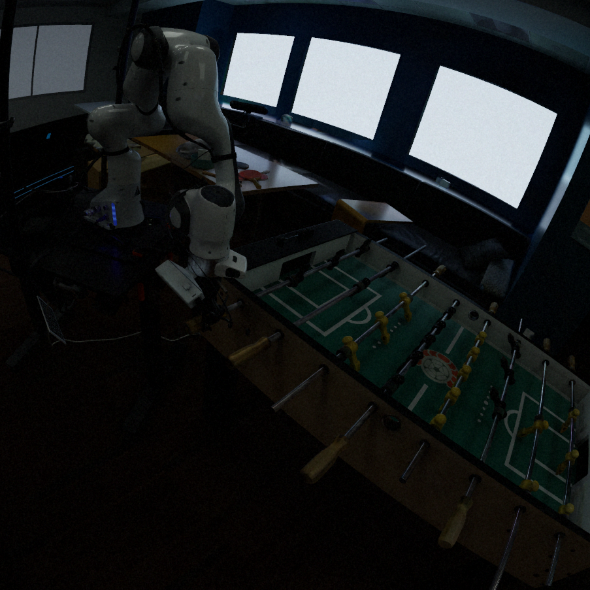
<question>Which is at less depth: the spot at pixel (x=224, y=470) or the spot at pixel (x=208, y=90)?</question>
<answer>The spot at pixel (x=208, y=90) sits closer.</answer>
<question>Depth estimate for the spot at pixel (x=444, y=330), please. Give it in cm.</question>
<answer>Depth: 118.0 centimeters.</answer>
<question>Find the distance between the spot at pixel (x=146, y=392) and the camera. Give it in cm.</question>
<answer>Its depth is about 143.0 centimeters.</answer>
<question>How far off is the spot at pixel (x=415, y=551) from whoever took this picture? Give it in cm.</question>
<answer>109.3 centimeters.</answer>
